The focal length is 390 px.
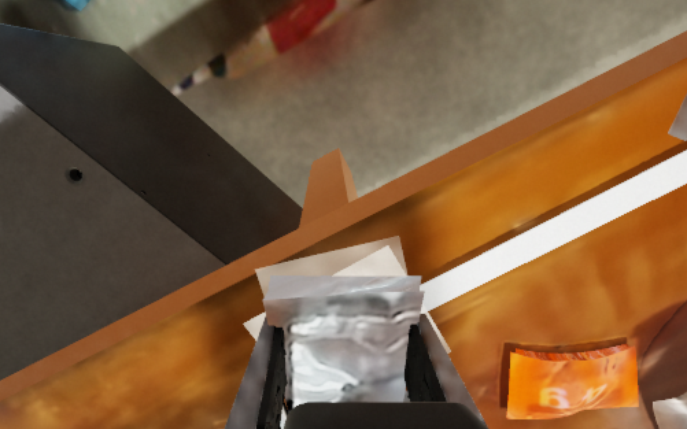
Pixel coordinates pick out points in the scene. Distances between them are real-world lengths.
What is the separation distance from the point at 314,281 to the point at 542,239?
7.8 centimetres

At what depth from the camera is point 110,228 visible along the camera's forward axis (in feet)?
0.924

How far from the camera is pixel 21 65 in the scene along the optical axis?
282 millimetres

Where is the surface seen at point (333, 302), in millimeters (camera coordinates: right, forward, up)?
(-3, 120, -27)

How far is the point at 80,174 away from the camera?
0.280m

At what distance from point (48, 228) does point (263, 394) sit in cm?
27.4

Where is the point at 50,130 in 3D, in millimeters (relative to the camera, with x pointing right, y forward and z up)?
(-201, 259, 57)

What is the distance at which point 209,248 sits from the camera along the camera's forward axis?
0.954 feet

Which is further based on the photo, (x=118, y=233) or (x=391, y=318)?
(x=118, y=233)

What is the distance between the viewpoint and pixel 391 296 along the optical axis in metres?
0.121

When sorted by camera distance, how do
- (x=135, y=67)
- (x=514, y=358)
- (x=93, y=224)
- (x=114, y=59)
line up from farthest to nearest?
(x=135, y=67), (x=114, y=59), (x=93, y=224), (x=514, y=358)

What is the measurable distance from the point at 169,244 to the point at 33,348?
0.510 feet

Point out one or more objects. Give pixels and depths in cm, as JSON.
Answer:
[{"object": "white strip", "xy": [617, 203], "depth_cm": 13.3}, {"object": "orange packet", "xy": [531, 396], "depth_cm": 15.2}]

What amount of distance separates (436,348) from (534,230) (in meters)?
0.054

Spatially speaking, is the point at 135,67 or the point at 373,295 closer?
the point at 373,295

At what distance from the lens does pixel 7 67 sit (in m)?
0.267

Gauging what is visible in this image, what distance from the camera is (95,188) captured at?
0.272 meters

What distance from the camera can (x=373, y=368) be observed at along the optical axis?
13.2cm
